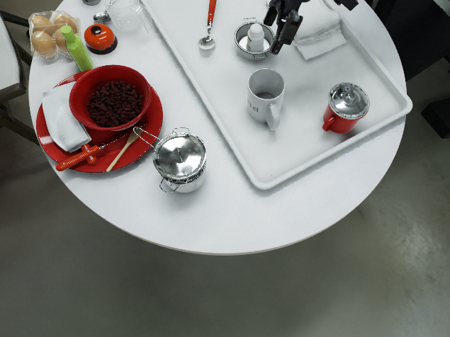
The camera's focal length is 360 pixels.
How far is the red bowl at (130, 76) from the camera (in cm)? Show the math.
Physical span ≈ 16.3 cm
Edges: (69, 97), (150, 97)
Apparent span = 150 - 69 = 81 px
Depth = focal length * physical span / apparent span = 360 * 16.3 / 81 = 72.4 cm
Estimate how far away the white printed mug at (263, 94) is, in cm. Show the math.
Physical span ≈ 11.9 cm
Edges: (260, 121), (268, 68)
Apparent span = sqrt((268 - 260)^2 + (121 - 68)^2) = 54 px
Depth = focal length * physical span / apparent span = 360 * 11.9 / 54 = 79.3 cm
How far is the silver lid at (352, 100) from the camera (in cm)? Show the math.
Physical span ≈ 9.4 cm
Edges: (328, 100), (369, 100)
Apparent span = 369 - 328 = 41 px
Depth = focal length * physical span / apparent span = 360 * 9.4 / 41 = 82.5 cm
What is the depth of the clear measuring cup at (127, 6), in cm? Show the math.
Physical span ≈ 7.7 cm
Edges: (109, 16), (138, 0)
Apparent span = sqrt((138 - 109)^2 + (16 - 0)^2) = 33 px
Depth = focal length * physical span / apparent span = 360 * 7.7 / 33 = 84.0 cm
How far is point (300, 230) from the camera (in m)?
0.77
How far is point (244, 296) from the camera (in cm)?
140.6
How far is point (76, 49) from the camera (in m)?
0.77
